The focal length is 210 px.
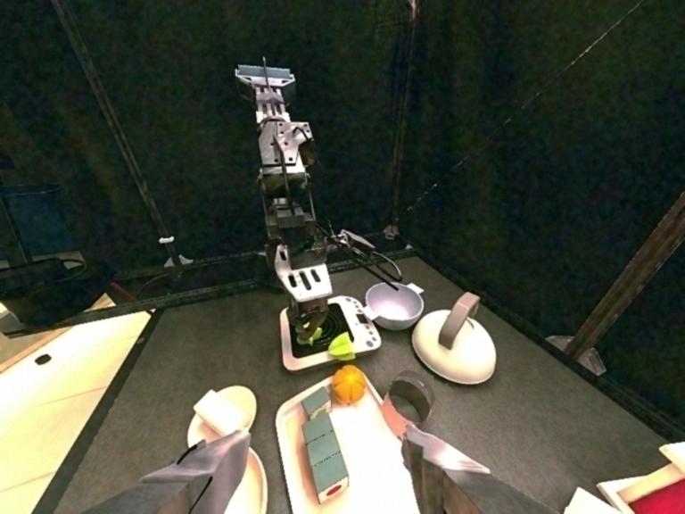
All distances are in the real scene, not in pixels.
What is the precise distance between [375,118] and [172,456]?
85.4 centimetres

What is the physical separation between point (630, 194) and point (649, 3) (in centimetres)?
22.0

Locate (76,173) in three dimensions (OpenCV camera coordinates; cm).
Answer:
(-71.0, -22.2, 56.0)

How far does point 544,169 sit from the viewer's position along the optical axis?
0.367m

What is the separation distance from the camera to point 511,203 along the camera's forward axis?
1.400ft

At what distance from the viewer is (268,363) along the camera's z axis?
381mm

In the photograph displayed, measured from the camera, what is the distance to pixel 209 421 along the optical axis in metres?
0.275

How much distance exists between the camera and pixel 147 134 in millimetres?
505

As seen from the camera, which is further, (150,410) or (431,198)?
(431,198)

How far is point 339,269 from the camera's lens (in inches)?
25.30

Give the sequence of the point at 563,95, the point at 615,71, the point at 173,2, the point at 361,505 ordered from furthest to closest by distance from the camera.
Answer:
the point at 173,2 → the point at 563,95 → the point at 615,71 → the point at 361,505

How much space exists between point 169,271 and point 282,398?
574 mm

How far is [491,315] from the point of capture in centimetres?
47.4

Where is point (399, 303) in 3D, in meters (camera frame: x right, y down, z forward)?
(0.135, 0.112, 0.502)

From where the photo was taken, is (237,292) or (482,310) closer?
(482,310)

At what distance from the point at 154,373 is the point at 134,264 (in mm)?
452

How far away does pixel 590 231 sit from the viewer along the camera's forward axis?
32.6 centimetres

